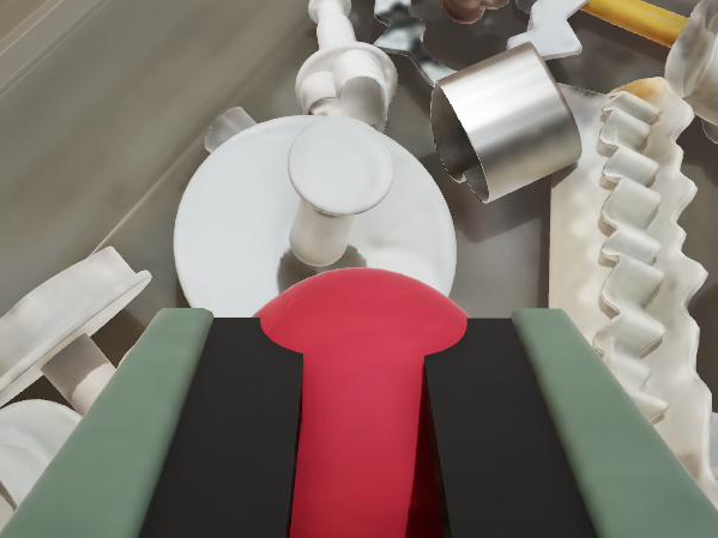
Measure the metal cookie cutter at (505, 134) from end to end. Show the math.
Real size: about 2.6 cm
Endpoints: (473, 64), (528, 183)
Apparent size = sqrt((528 - 473)^2 + (183 - 64)^2) = 131 px
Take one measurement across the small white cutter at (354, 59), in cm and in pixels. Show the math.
Real size: about 1.7 cm
Endpoints: (314, 53), (394, 66)
Apparent size = sqrt((394 - 314)^2 + (66 - 53)^2) = 81 px
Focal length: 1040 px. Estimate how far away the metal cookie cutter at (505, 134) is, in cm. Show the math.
Distance from the camera = focal length * real size / apparent size = 1040 * 2.6 / 131 = 20.6 cm
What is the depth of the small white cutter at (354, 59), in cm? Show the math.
Distance from the camera = focal length * real size / apparent size = 1040 * 1.7 / 81 = 21.8 cm
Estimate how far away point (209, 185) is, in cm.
20.0
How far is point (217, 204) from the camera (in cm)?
19.9
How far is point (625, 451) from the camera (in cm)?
6.1
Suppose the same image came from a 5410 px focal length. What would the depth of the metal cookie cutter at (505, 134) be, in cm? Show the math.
Distance from the camera = focal length * real size / apparent size = 5410 * 2.6 / 131 = 107.4 cm
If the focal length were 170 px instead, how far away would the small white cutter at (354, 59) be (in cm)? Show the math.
Distance from the camera = focal length * real size / apparent size = 170 * 1.7 / 81 = 3.6 cm
